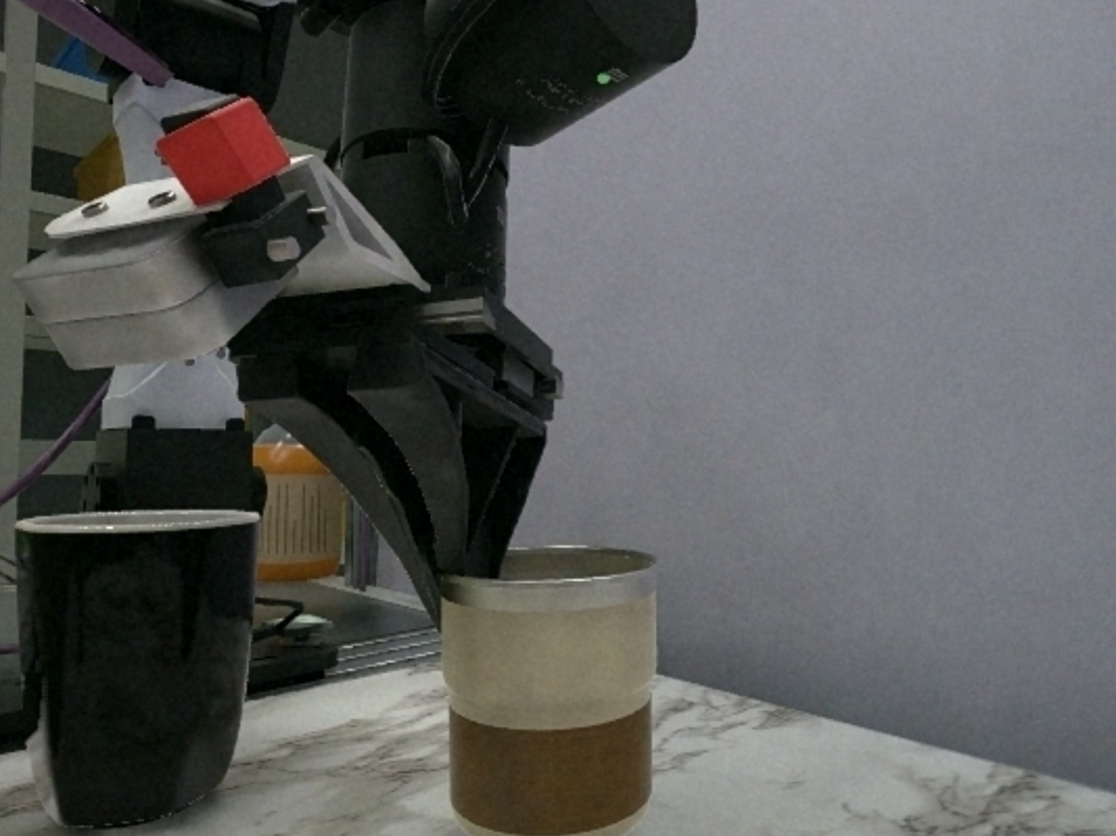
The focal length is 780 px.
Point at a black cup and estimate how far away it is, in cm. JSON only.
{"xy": [111, 707], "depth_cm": 27.8}
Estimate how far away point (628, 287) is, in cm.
61.6
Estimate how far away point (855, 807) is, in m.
0.308
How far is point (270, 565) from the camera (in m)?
0.861
